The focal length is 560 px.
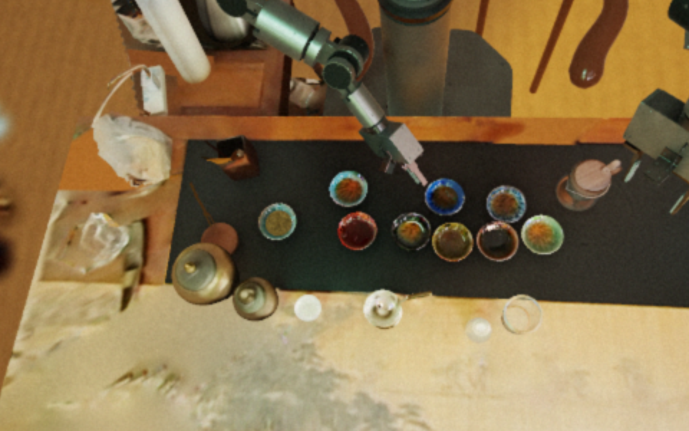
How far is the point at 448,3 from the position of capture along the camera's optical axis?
1.14 m

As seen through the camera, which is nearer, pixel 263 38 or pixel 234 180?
pixel 263 38

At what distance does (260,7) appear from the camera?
1.08 metres

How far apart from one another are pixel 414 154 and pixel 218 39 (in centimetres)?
73.1

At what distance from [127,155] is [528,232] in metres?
0.91

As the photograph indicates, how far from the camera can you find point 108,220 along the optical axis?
132.9cm

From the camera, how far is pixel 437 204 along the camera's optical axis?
1238mm

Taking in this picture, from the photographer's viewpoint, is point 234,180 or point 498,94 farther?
point 498,94

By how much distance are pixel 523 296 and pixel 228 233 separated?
0.65 meters

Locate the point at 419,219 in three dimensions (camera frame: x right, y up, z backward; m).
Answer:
(0.165, -0.008, -1.228)

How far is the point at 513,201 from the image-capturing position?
122.0 centimetres

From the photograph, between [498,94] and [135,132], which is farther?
[498,94]

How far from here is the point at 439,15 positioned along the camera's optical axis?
1.15m

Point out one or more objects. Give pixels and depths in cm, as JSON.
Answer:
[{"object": "tea strainer", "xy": [386, 308], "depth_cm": 117.4}, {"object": "glass ashtray", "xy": [98, 237], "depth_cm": 129.9}, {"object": "bright blue tea cup", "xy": [448, 197], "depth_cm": 124.0}, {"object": "crumpled whitish bag", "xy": [131, 157], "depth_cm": 128.5}, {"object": "blue-brown glazed bowl", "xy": [500, 200], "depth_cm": 122.4}, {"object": "large bronze jar", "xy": [228, 267], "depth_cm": 114.3}]

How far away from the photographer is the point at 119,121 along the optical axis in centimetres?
136.0

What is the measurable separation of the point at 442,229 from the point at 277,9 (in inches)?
22.03

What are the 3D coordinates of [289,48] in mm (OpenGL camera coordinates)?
(-106, 322, -1084)

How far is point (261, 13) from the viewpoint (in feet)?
3.48
